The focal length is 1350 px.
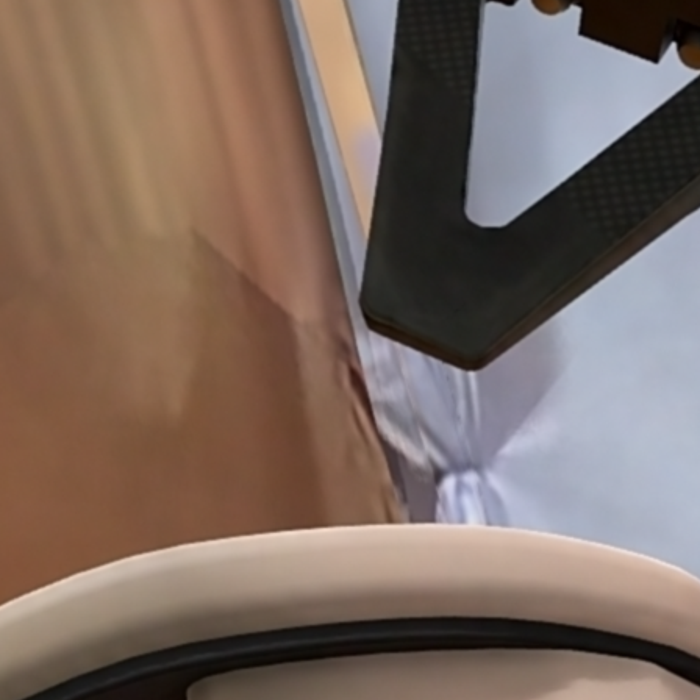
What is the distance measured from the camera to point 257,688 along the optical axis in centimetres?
9.0

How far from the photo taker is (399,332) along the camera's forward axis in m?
0.145

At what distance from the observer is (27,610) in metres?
0.090

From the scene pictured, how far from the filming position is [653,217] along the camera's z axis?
0.150 meters

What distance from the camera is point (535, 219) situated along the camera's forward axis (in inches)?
5.85

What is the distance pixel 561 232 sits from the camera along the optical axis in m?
0.148

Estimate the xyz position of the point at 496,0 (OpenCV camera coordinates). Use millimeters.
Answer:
(20, -47, 188)

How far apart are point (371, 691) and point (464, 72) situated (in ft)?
0.292

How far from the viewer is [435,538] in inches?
3.66

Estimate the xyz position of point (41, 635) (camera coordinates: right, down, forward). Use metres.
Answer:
(-0.020, 0.019, 0.089)

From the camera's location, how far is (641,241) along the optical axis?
153 millimetres

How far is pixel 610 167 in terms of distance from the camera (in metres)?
0.151

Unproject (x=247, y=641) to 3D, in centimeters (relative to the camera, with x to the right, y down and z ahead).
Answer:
(-0.7, 2.0, 9.0)
